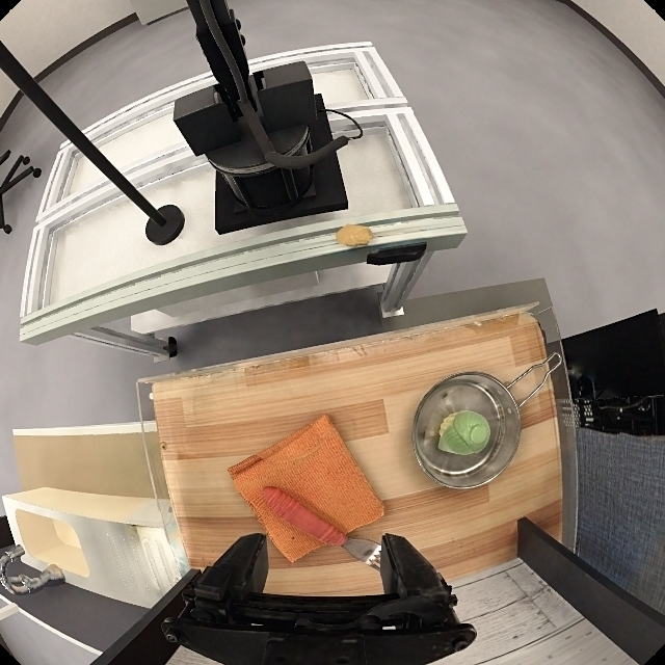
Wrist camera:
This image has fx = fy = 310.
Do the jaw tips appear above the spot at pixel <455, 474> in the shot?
No.
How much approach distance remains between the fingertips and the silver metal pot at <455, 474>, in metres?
0.119 m from the fingertips.
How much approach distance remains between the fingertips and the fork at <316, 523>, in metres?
0.106 m from the fingertips.
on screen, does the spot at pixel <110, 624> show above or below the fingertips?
The spot at pixel <110, 624> appears below the fingertips in the photo.
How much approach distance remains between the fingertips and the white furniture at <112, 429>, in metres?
0.220 m from the fingertips.
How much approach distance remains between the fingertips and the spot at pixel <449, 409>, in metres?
0.124 m from the fingertips.
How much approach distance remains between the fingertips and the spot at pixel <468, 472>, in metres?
0.118 m from the fingertips.
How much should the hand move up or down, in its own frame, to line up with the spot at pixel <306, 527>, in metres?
You'd move 0.043 m down.
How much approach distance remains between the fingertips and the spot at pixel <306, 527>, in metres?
0.105 m from the fingertips.
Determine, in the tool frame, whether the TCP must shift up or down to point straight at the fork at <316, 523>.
Go down.
